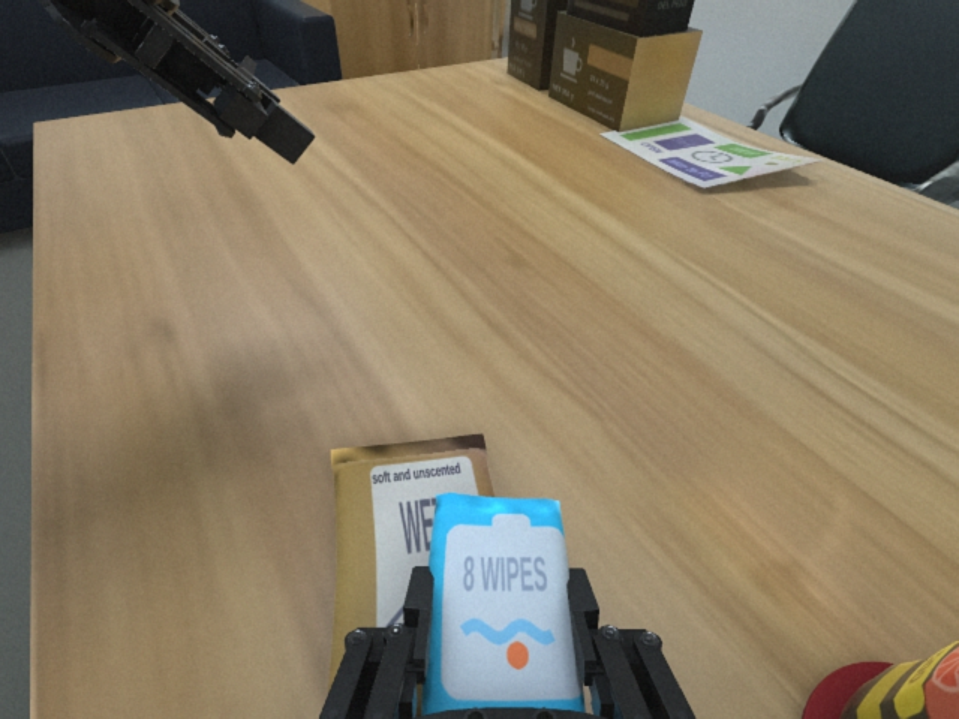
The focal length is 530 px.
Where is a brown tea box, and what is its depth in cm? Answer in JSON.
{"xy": [619, 90], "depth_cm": 61.3}
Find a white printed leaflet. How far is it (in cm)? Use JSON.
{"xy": [714, 159], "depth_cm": 57.5}
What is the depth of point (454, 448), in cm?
26.3
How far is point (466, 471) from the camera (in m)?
0.240
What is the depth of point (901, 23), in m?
1.204
